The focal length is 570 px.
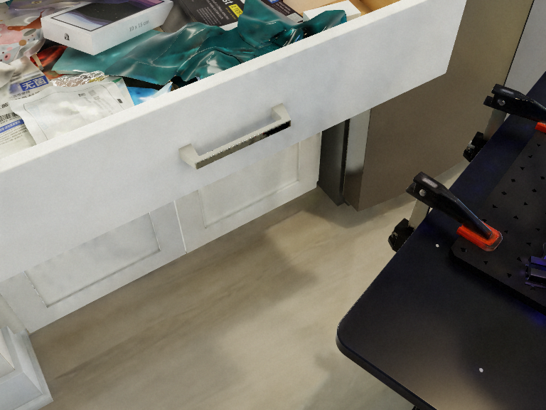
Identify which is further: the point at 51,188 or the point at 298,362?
the point at 298,362

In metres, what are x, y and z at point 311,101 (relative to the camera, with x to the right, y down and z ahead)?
(0.052, -0.140, 0.764)

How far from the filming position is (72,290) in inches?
49.22

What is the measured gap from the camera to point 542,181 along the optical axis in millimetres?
662

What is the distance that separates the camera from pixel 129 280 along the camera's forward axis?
4.367ft

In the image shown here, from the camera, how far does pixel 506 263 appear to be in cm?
58.8

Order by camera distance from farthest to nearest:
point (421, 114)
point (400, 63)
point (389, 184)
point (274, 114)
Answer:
point (389, 184) > point (421, 114) > point (400, 63) > point (274, 114)

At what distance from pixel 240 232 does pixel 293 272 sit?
194 mm

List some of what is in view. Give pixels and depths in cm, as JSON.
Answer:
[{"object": "white picture box", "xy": [101, 35], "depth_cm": 77.5}, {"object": "drawer", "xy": [374, 55], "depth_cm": 77.4}]

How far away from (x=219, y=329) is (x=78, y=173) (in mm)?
835

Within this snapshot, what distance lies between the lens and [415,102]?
1271 mm

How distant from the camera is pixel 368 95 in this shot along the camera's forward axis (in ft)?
2.72

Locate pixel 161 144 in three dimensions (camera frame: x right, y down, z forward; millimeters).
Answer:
(-130, -70, 662)

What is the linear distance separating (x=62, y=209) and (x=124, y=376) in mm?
777

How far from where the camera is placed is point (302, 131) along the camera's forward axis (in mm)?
797

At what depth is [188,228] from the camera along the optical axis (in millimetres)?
1325

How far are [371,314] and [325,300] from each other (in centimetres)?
87.4

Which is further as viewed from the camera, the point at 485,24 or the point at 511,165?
the point at 485,24
